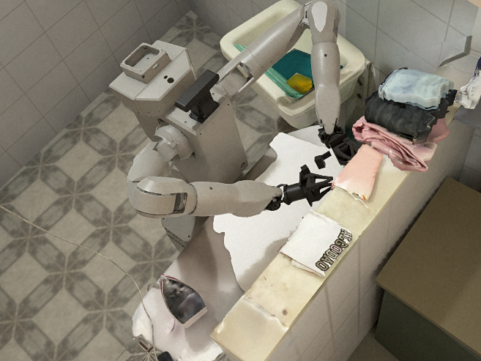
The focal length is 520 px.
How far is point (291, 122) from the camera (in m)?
2.423
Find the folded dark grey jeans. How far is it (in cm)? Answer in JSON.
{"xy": [418, 121], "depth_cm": 152.3}
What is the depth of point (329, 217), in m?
1.547
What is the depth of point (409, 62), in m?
2.069
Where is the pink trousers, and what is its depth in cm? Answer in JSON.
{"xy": [402, 153], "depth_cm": 158.9}
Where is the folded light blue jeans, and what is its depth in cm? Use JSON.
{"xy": [427, 92], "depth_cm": 149.0}
